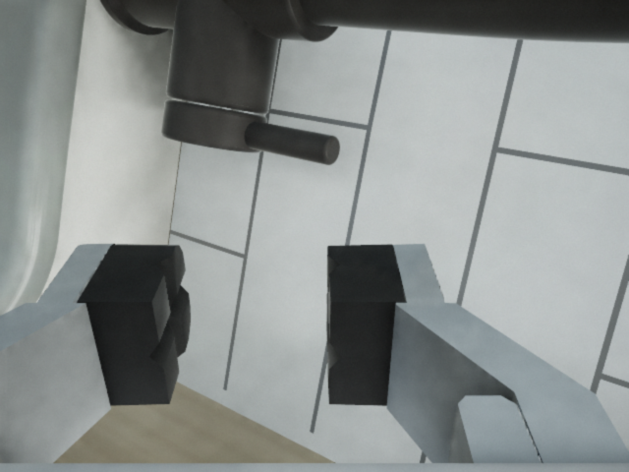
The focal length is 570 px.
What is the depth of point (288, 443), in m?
0.188
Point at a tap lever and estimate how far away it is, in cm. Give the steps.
Position in the image: (255, 128)
Edges: (162, 118), (339, 149)
Span in the image = sqrt((339 - 162)**2 + (149 - 118)**2) = 180 px
True span ~ 5.0 cm
Depth = focal length * true span / span in the image = 570 * 5.0 / 180 = 15.8 cm
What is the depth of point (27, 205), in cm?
15.7
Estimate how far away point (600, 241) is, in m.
0.139
